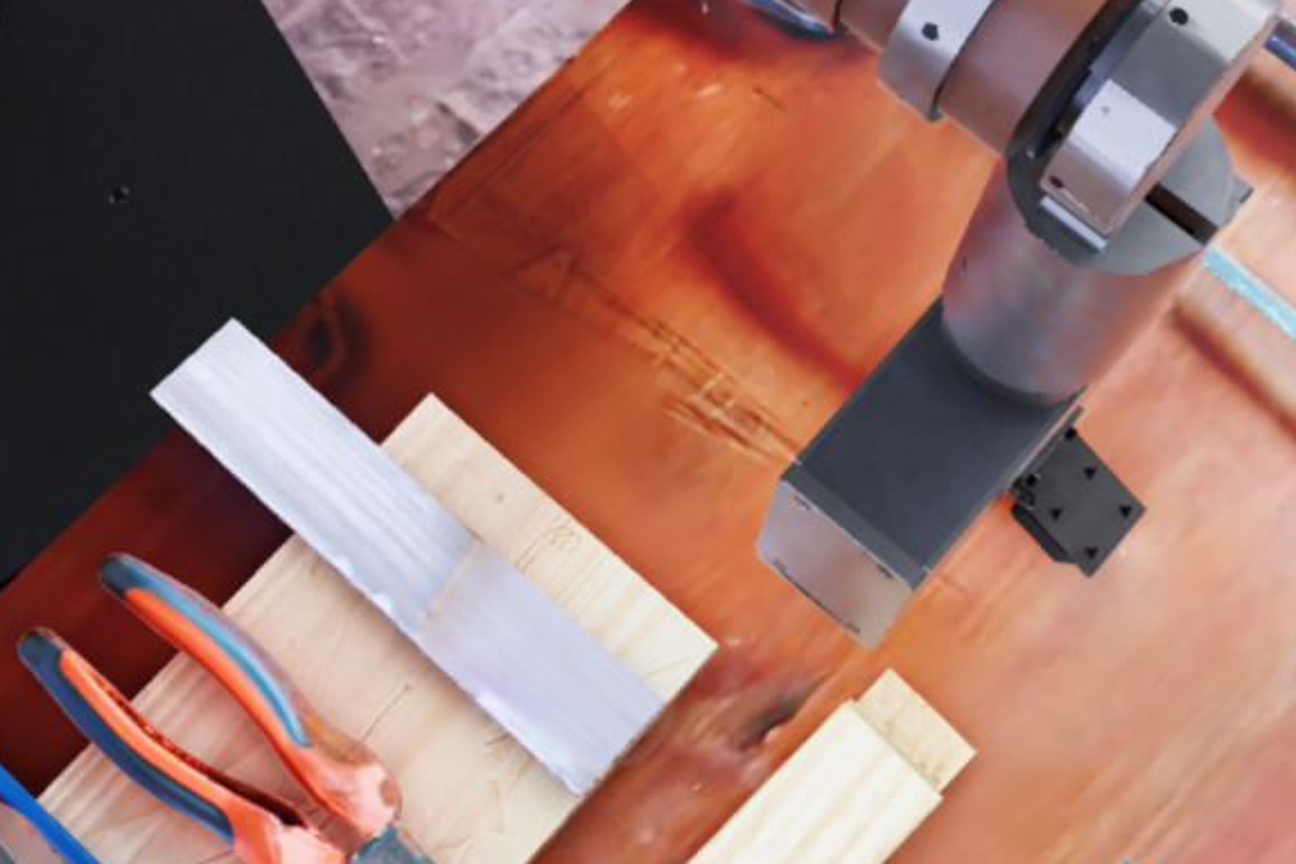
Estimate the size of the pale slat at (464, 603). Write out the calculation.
Real span ≈ 21.4 cm
Opposite edges: (195, 352), (622, 750)
Apparent span = √((622 - 195)² + (750 - 352)²) = 584 px
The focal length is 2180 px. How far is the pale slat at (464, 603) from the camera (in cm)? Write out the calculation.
Distance = focal length · real span / apparent span = 2180 · 21.4 / 584 = 79.9 cm
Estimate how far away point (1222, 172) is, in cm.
46.1
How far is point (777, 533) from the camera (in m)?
0.587
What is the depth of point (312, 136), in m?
1.341
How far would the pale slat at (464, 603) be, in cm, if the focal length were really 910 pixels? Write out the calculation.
Distance = focal length · real span / apparent span = 910 · 21.4 / 584 = 33.3 cm
